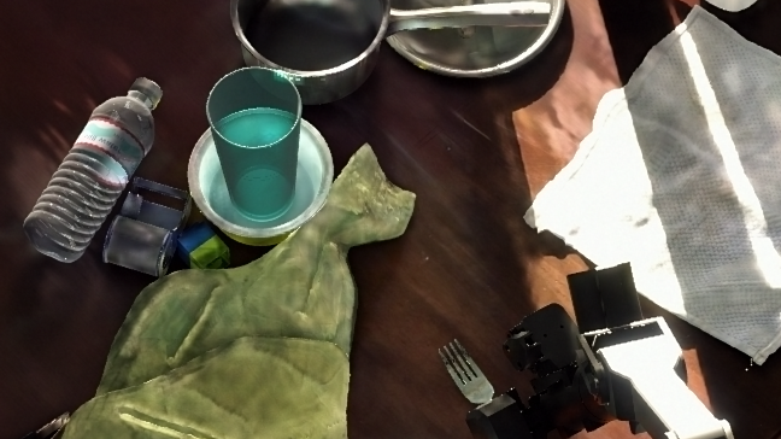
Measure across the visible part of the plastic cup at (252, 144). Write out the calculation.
True span ≈ 7.7 cm
Opposite edges: (214, 144), (298, 144)
Span in pixels = 298 - 214 = 84 px
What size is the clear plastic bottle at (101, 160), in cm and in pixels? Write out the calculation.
True span ≈ 18.3 cm
Opposite edges: (43, 254), (143, 95)
Span in pixels = √((143 - 43)² + (254 - 95)²) = 188 px
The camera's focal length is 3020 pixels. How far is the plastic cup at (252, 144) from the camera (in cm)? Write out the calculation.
Depth = focal length × true span / span in pixels = 3020 × 7.7 / 84 = 276.8 cm
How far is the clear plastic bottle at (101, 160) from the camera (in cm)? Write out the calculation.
Depth = focal length × true span / span in pixels = 3020 × 18.3 / 188 = 294.0 cm
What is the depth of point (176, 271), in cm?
281.6
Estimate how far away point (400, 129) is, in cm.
293.0
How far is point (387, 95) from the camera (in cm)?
294.7
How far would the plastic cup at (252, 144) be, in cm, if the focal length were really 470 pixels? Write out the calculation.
Depth = focal length × true span / span in pixels = 470 × 7.7 / 84 = 43.1 cm
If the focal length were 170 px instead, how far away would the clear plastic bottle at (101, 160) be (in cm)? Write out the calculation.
Depth = focal length × true span / span in pixels = 170 × 18.3 / 188 = 16.5 cm
